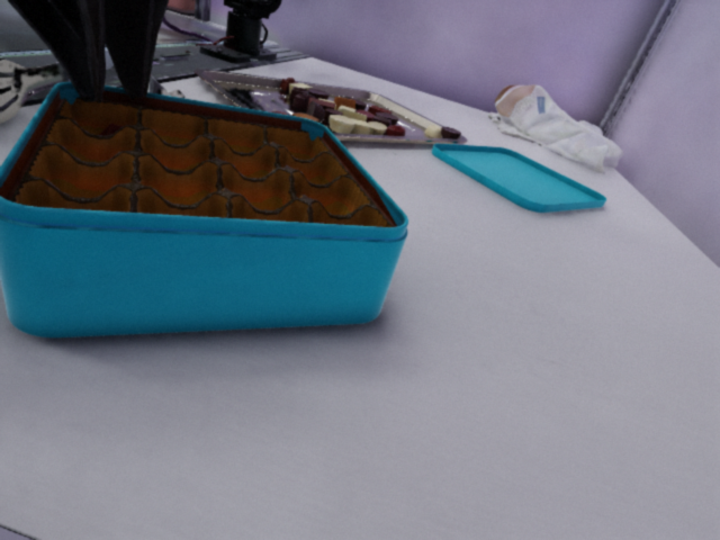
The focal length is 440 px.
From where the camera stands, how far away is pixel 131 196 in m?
0.21

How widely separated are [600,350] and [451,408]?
13.9cm

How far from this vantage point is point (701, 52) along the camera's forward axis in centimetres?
77.5

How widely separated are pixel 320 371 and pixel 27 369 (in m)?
0.12

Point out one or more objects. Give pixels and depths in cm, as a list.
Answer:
- blue box lid (527, 173): 63.9 cm
- white cloth (530, 116): 91.8 cm

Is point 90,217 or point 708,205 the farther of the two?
point 708,205

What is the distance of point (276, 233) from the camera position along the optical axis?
0.654 ft

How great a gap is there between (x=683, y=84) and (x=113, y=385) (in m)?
1.00

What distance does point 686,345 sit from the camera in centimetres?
32.8

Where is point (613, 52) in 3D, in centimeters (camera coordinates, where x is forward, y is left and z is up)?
(98.2, -56.0, 48.0)

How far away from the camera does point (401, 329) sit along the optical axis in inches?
10.12

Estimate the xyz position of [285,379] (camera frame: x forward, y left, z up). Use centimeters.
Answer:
(20.3, 3.4, -5.0)

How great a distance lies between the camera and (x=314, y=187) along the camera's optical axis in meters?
0.29

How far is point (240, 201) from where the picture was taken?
235mm

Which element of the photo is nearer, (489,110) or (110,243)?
(110,243)

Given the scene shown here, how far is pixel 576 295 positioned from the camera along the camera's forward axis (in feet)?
1.16

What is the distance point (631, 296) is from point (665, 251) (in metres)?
0.18

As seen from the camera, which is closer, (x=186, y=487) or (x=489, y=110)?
(x=186, y=487)
